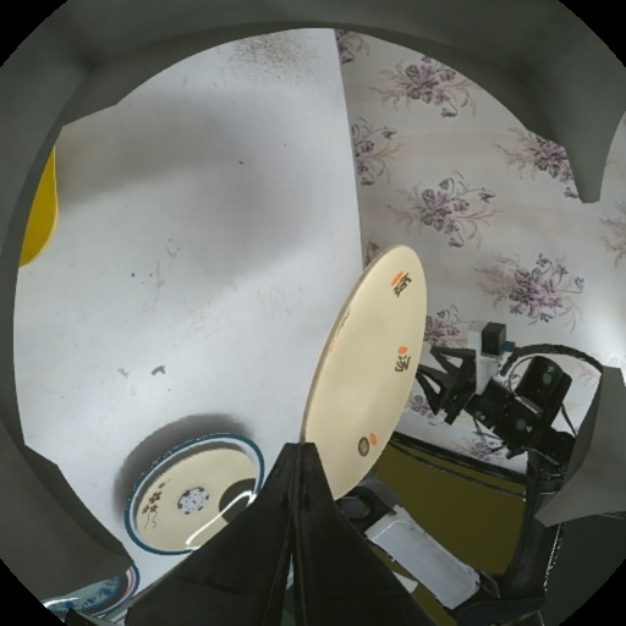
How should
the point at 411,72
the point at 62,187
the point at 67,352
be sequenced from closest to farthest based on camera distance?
the point at 62,187 < the point at 67,352 < the point at 411,72

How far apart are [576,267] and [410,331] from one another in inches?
13.68

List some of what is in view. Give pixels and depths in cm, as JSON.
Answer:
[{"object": "light yellow plate", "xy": [225, 475], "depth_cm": 25.7}, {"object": "beige plate", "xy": [367, 351], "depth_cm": 15.6}]

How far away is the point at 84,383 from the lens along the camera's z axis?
0.471 feet

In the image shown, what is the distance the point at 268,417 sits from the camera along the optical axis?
31.5 centimetres

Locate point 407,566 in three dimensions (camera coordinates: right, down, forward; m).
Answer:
(0.132, 0.354, 0.249)

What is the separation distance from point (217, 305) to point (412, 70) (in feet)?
1.42

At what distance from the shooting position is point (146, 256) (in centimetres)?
16.9

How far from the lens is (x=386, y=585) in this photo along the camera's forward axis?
0.03 m

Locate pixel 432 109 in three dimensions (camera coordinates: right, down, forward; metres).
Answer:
(0.178, -0.305, 0.304)

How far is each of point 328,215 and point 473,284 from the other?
27.7cm

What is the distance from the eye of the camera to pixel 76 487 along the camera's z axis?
0.13 m

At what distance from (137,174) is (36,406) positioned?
179 millimetres

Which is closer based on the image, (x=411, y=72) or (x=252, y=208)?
(x=252, y=208)

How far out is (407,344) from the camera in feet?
0.66

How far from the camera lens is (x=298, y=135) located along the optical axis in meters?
0.25

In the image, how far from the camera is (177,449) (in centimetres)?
19.5

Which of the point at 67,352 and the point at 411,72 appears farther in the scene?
the point at 411,72
